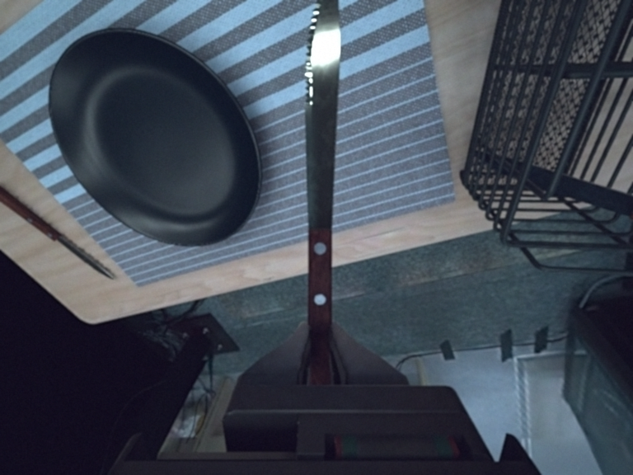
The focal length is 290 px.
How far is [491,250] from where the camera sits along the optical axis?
1.089 meters

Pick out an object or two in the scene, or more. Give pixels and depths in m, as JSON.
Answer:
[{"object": "knife", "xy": [325, 12], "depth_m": 0.120}, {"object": "black wire cutlery basket", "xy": [570, 148], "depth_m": 0.127}, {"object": "black plate", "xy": [194, 129], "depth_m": 0.283}]

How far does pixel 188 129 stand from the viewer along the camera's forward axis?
28.4cm

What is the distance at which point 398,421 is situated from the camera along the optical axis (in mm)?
75

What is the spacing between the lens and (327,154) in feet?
0.441

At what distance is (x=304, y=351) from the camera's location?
11.6 centimetres

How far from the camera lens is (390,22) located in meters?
0.227

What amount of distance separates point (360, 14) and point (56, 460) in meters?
1.664

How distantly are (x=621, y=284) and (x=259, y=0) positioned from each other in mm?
1517

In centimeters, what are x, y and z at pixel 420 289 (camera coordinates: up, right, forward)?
(-22.2, 44.3, 123.8)

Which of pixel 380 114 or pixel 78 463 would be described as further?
pixel 78 463

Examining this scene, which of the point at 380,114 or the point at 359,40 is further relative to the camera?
the point at 380,114

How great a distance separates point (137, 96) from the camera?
0.273 meters

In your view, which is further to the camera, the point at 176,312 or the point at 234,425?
the point at 176,312

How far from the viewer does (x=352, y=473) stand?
64 mm

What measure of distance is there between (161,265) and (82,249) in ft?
0.383

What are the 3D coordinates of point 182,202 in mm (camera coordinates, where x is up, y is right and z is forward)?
(40, -153, 332)

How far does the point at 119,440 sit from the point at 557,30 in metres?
1.880
